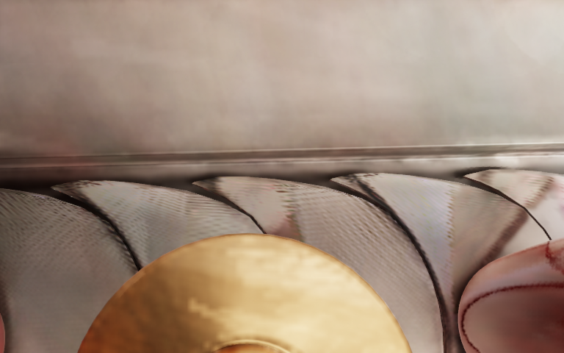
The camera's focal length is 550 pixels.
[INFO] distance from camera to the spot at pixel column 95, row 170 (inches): 12
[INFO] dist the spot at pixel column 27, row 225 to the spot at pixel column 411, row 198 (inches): 8
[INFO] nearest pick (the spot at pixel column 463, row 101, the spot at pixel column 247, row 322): spot at pixel column 247, row 322
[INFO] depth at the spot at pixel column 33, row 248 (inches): 11
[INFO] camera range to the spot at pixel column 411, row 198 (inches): 12
